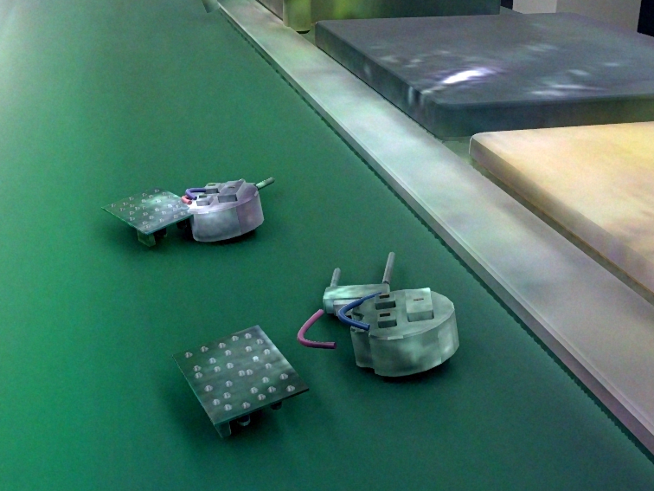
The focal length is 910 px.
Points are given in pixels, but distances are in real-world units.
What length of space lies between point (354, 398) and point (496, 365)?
0.198ft

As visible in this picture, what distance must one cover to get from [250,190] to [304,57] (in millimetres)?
418

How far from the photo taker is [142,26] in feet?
3.46

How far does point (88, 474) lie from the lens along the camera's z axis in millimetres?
286

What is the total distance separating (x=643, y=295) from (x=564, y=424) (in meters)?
0.12

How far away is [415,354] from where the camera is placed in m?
0.33

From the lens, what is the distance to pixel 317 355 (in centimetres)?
35.7

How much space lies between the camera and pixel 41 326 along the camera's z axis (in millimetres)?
377

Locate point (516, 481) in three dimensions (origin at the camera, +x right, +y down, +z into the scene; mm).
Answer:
(59, 74, 285)

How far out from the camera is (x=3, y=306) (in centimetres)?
39.2

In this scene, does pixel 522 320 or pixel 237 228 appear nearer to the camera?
pixel 522 320

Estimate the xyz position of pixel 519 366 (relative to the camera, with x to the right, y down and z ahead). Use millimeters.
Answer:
(74, 47, 350)

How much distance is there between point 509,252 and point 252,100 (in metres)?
0.36

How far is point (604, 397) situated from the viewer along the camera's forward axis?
0.33m

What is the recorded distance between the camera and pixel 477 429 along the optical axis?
1.020 ft

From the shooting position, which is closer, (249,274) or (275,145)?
(249,274)

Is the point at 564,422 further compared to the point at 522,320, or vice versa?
the point at 522,320

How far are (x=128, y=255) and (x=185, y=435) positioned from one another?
0.16 meters

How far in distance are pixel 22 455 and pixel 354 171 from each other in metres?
0.32

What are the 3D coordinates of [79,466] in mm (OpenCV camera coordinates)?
(-79, 70, 290)

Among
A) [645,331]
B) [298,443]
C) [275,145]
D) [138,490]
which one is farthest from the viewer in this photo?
[275,145]

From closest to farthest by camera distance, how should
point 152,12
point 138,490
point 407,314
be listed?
point 138,490
point 407,314
point 152,12

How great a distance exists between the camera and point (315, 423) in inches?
12.33
